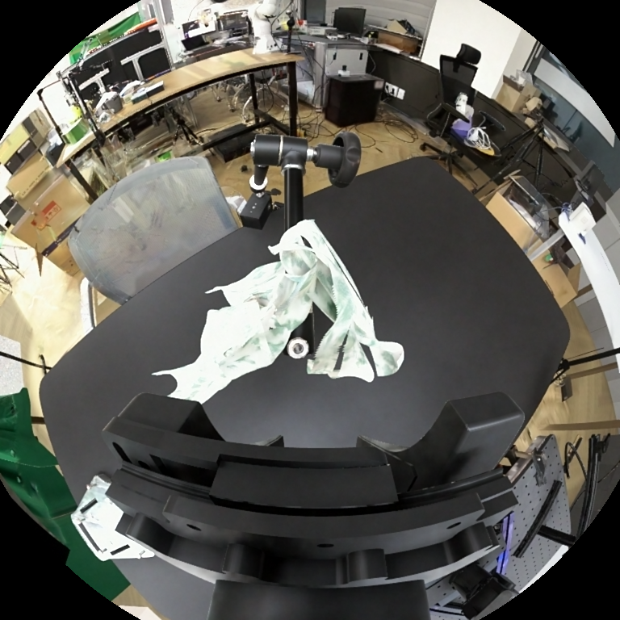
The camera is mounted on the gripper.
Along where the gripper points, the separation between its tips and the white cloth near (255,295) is 11 cm.
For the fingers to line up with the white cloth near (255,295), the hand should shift 6 cm left.
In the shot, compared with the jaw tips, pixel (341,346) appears higher.
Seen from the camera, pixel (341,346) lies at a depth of 38 cm.
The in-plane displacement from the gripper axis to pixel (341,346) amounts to 4 cm right and 6 cm down.
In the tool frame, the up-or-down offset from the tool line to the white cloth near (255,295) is 7 cm up.
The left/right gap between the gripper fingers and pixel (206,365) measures 10 cm left.
